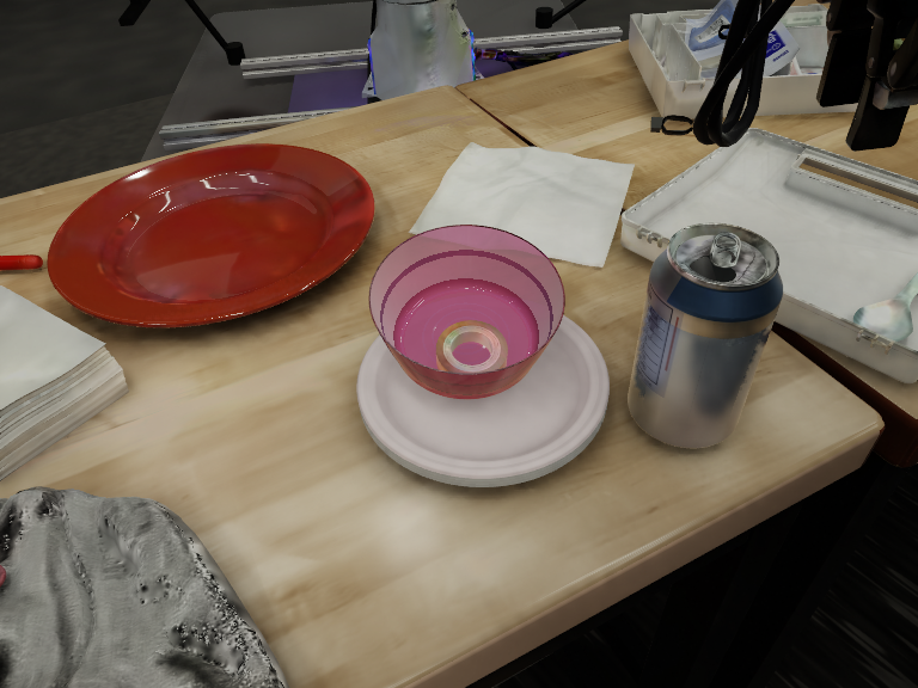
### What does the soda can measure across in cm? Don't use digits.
Six centimetres

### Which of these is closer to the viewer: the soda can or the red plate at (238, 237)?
The soda can

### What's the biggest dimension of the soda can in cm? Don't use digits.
Thirteen centimetres

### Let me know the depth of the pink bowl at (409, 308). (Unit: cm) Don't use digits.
Forty-seven centimetres

